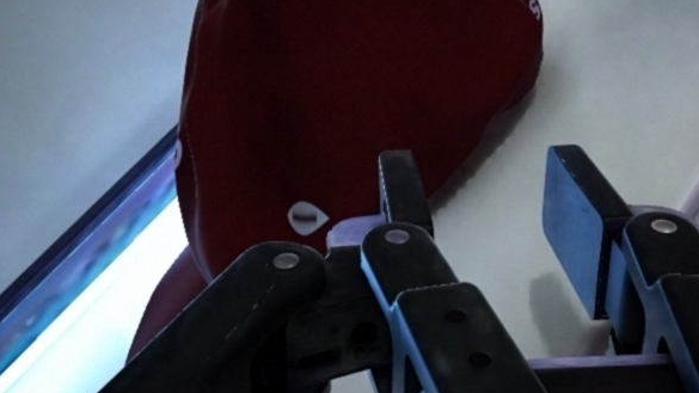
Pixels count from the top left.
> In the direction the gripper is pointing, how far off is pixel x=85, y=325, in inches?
11.4 inches
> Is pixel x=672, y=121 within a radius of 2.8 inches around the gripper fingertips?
No
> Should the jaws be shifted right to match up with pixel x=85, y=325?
No
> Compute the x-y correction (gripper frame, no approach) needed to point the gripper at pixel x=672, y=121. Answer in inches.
Right 3.0 inches and down 0.4 inches
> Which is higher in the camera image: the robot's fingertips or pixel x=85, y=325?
The robot's fingertips
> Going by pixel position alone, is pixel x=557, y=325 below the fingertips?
Yes
